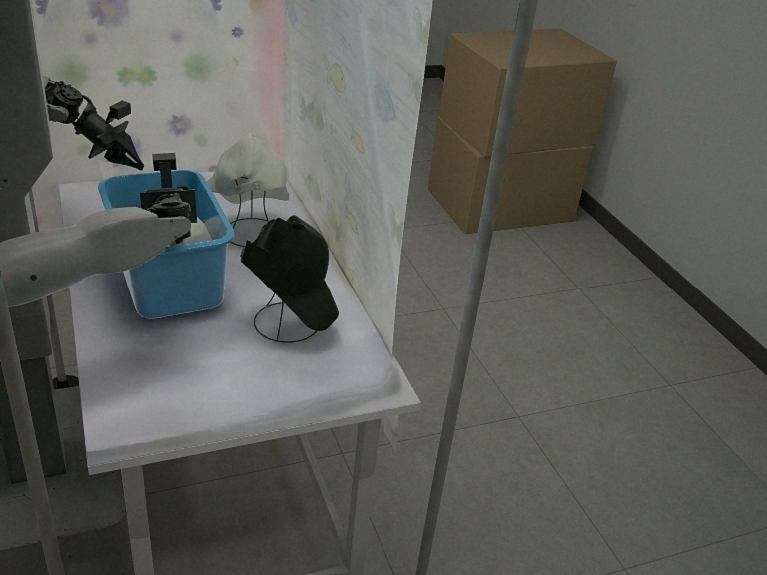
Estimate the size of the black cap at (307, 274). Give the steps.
Actual size: about 20.7 cm
Edge pixels: (260, 228), (334, 301)
Apparent size = sqrt((334 - 260)^2 + (301 - 228)^2) = 104 px
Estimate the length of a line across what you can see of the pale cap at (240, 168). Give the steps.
Actual size: about 16.0 cm
Edge pixels: (214, 170), (285, 165)
Apparent size = sqrt((285 - 214)^2 + (170 - 165)^2) = 71 px
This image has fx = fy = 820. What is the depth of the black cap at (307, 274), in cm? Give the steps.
Distance = focal length * actual size / apparent size = 820 * 20.7 / 104 = 163.2 cm
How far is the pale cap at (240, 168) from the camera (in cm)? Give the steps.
Distance = focal length * actual size / apparent size = 820 * 16.0 / 71 = 184.8 cm
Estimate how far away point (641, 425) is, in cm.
265.2
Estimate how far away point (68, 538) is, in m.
1.836
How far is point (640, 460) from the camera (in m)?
2.521
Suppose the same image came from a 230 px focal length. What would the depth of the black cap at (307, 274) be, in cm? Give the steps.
Distance = focal length * actual size / apparent size = 230 * 20.7 / 104 = 45.8 cm
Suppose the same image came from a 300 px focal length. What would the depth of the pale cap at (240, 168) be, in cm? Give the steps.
Distance = focal length * actual size / apparent size = 300 * 16.0 / 71 = 67.6 cm
